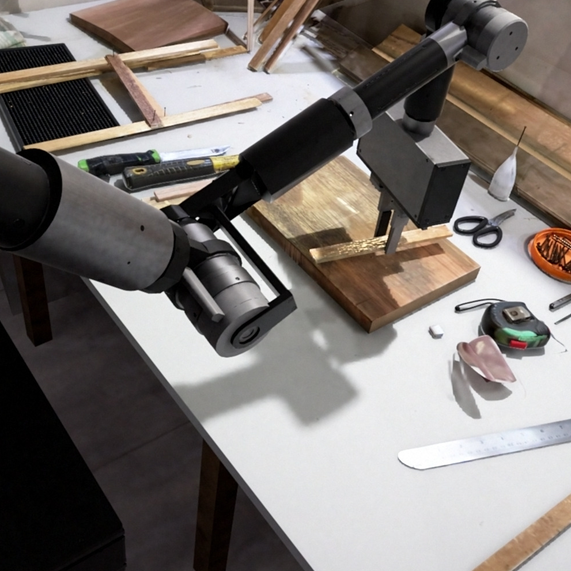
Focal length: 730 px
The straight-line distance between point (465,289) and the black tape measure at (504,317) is 0.08 m.
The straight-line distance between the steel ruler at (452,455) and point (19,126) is 0.77 m.
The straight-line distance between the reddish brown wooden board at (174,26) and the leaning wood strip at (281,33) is 0.21 m.
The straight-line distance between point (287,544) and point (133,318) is 0.32 m.
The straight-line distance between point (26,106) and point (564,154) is 0.83 m.
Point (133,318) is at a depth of 0.85 m.
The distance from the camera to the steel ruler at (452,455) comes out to 0.76 m.
